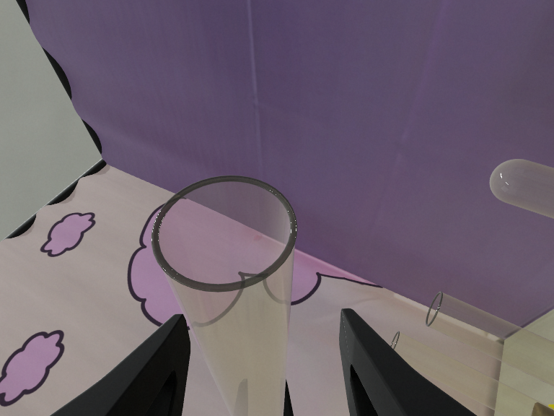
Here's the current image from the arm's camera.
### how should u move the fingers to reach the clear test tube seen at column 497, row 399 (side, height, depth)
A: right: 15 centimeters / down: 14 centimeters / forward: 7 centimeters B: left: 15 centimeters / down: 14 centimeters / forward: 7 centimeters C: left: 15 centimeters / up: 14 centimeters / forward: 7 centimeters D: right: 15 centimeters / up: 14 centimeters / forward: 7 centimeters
A: right: 15 centimeters / down: 14 centimeters / forward: 7 centimeters

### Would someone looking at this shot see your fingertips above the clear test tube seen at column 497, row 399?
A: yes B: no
A: yes

